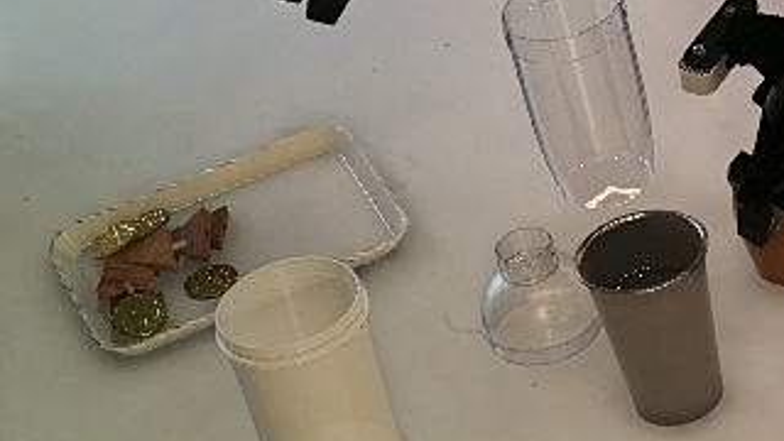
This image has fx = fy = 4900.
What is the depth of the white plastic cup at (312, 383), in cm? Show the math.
Physical size ≈ 9.0 cm
Endpoints: (247, 405), (379, 361)
Apparent size = √((379 - 247)² + (405 - 361)²) = 139 px
Depth = focal length × physical size / apparent size = 4900 × 9.0 / 139 = 317.3 cm
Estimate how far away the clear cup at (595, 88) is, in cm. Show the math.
Physical size ≈ 8.2 cm
Endpoints: (527, 103), (641, 78)
Apparent size = √((641 - 527)² + (103 - 78)²) = 117 px
Depth = focal length × physical size / apparent size = 4900 × 8.2 / 117 = 343.4 cm
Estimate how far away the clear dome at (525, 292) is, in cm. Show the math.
Physical size ≈ 9.1 cm
Endpoints: (499, 240), (559, 359)
Apparent size = √((559 - 499)² + (359 - 240)²) = 133 px
Depth = focal length × physical size / apparent size = 4900 × 9.1 / 133 = 335.3 cm
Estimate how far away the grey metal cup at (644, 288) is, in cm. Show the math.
Physical size ≈ 14.2 cm
Endpoints: (636, 213), (659, 425)
Apparent size = √((659 - 636)² + (425 - 213)²) = 213 px
Depth = focal length × physical size / apparent size = 4900 × 14.2 / 213 = 326.7 cm
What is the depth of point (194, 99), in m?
3.69
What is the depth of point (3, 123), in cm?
371.4
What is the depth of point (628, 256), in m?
3.25
